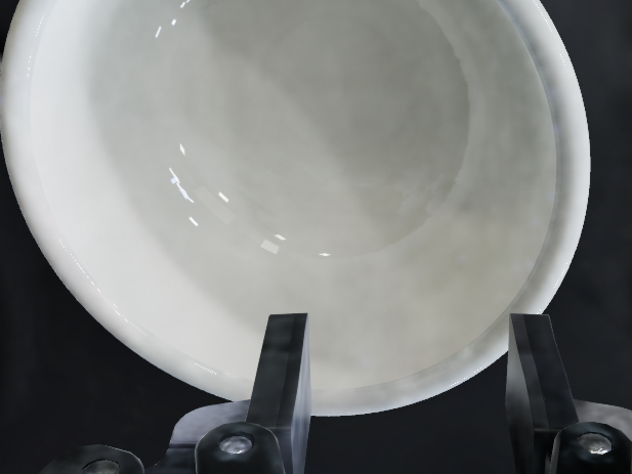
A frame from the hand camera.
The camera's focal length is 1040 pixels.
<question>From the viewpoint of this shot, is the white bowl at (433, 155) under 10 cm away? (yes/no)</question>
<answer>No.</answer>
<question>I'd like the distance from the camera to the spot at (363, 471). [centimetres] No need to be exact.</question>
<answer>Approximately 34 cm.</answer>
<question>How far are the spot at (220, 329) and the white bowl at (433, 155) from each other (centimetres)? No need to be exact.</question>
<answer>Roughly 7 cm.</answer>
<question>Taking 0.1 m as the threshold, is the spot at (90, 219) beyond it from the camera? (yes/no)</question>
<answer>Yes.</answer>
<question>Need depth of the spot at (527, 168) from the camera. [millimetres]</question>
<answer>The spot at (527, 168) sits about 247 mm away.</answer>
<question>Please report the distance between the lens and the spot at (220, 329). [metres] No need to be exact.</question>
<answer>Around 0.27 m.</answer>
